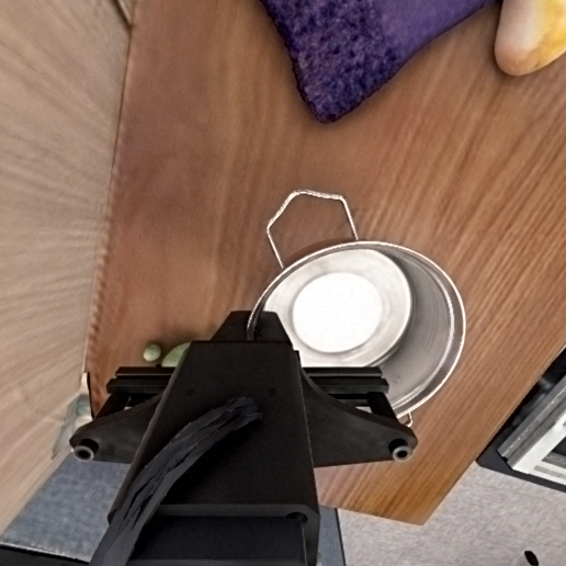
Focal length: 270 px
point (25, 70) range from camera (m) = 0.082
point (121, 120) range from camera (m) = 0.140
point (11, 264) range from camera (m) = 0.107
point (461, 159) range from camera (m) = 0.161
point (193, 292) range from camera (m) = 0.186
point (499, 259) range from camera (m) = 0.190
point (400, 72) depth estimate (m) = 0.140
